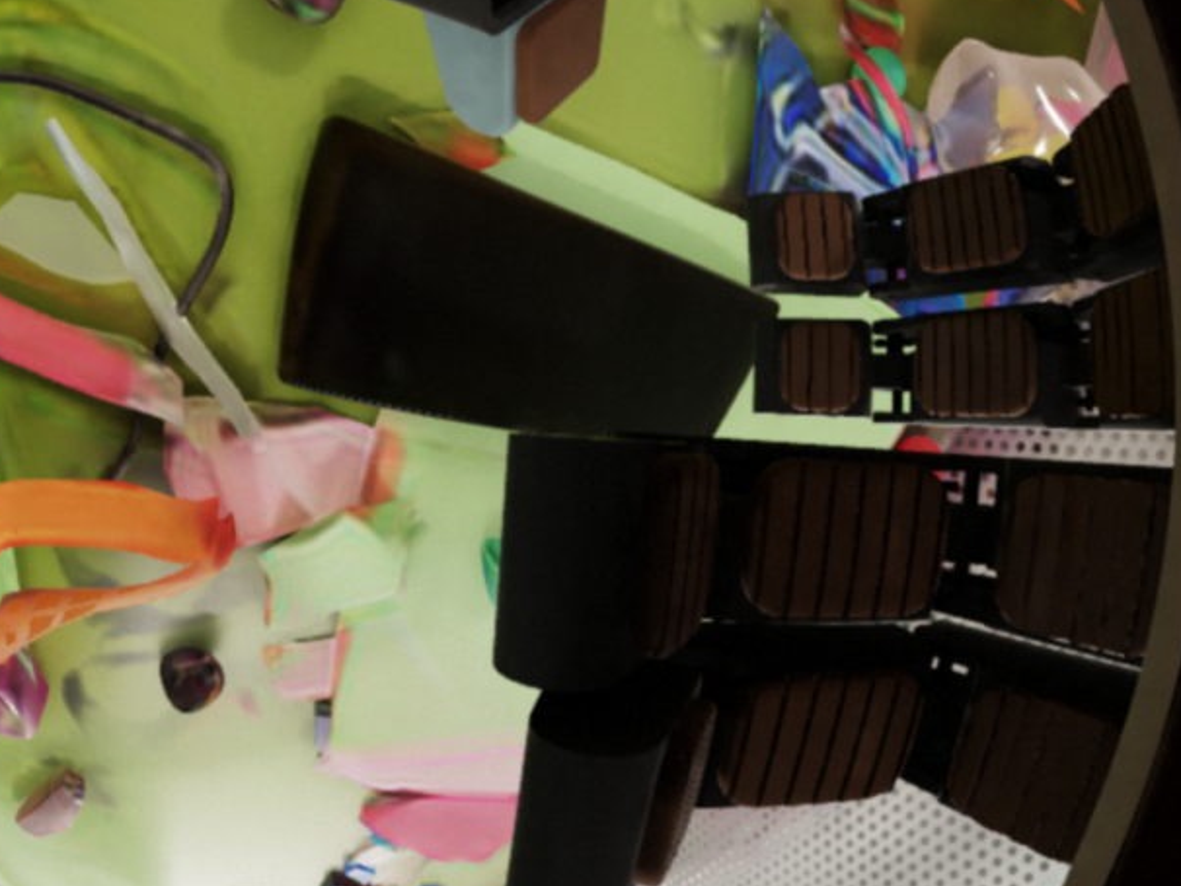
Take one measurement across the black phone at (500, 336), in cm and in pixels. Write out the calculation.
True size ≈ 7.9 cm
Edge pixels: (465, 424), (554, 202)
Apparent size = √((554 − 465)² + (424 − 202)²) = 239 px
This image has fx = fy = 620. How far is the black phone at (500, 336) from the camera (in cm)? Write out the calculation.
Distance = focal length × true size ÷ apparent size = 620 × 7.9 ÷ 239 = 20.5 cm
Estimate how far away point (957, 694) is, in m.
0.061
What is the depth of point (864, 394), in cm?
10.7
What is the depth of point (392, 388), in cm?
19.6
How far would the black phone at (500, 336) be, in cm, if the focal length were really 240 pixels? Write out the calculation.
Distance = focal length × true size ÷ apparent size = 240 × 7.9 ÷ 239 = 7.9 cm
